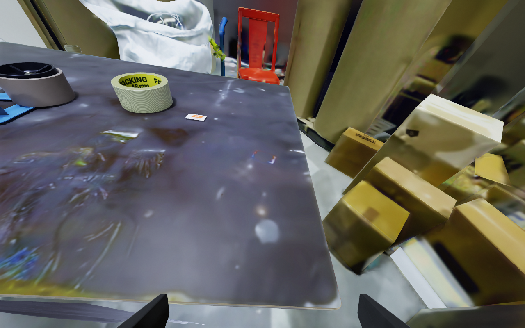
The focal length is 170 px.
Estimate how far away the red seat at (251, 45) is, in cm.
189.6
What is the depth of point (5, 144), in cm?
24.3
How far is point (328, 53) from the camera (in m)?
1.387
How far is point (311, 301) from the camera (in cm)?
16.3
